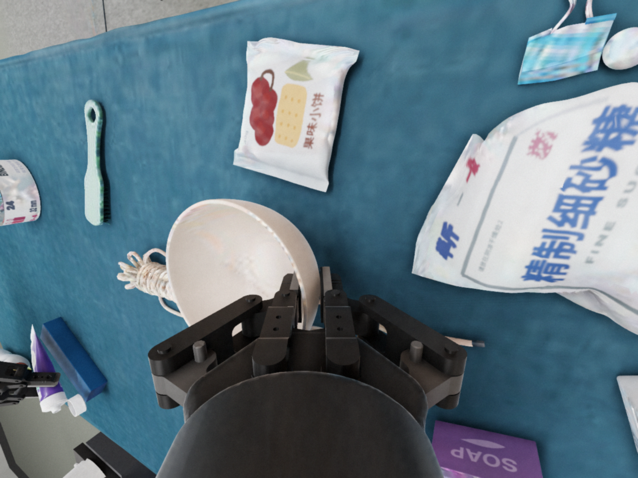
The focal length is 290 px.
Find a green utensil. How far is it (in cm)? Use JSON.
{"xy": [92, 193], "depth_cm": 38.7}
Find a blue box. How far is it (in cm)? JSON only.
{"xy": [73, 355], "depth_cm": 54.2}
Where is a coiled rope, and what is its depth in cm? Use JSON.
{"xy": [149, 271], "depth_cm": 34.6}
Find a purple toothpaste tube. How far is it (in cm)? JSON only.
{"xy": [55, 393], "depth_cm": 49.8}
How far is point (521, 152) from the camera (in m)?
0.152
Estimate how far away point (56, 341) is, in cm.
54.2
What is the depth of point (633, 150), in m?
0.130
